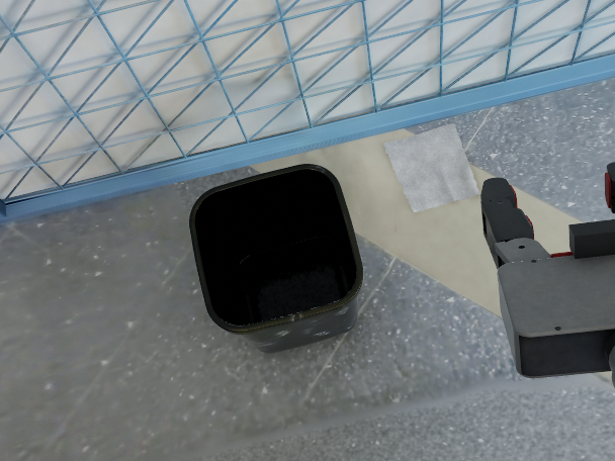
The nearer to the camera, of the surface at (536, 264) and the black bin near (301, 225), is the surface at (536, 264).
From where the picture was taken, the surface at (600, 295) is about 2.4 feet away.
From where the picture was taken, the grey cloth near (423, 157) is about 4.8 feet away.
The range from the camera to the surface at (320, 193) is 4.3 feet.
From the lens, the surface at (319, 171) is about 4.0 feet away.
Checking the surface at (258, 248) against the surface at (512, 268), the farther from the camera turns out to be the surface at (258, 248).
